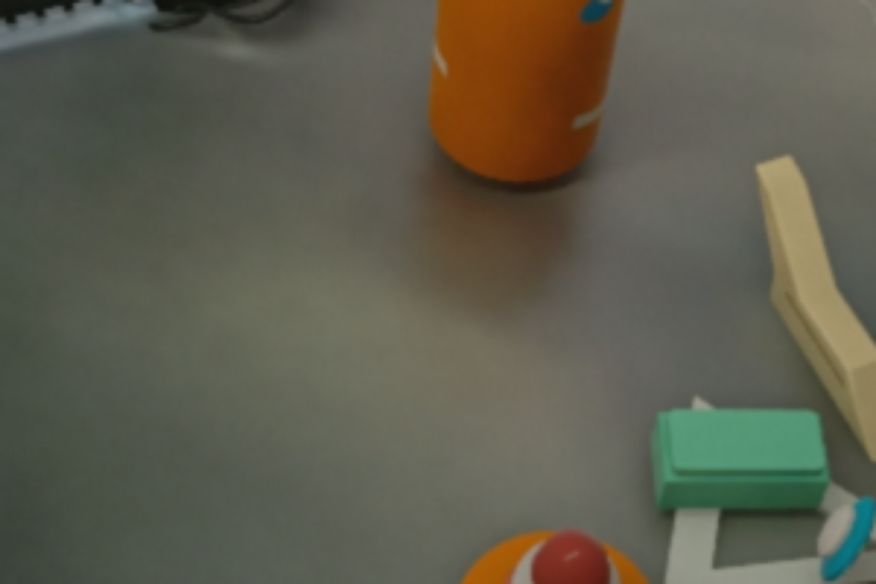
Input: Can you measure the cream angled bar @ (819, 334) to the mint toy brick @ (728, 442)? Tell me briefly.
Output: Just about 6.5cm.
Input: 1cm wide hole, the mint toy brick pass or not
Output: no
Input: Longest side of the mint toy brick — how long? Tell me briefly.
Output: Probably 5.8cm.
